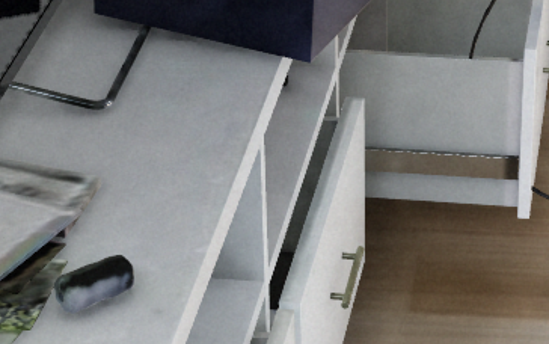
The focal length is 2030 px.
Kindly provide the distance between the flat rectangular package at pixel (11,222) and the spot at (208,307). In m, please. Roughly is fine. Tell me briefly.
Roughly 0.3 metres.
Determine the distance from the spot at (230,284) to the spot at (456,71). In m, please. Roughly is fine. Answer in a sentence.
The distance is about 0.7 metres.
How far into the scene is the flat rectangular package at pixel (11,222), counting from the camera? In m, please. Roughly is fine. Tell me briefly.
Depth: 1.9 metres.
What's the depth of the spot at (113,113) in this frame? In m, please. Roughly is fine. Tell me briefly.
Approximately 2.1 metres.
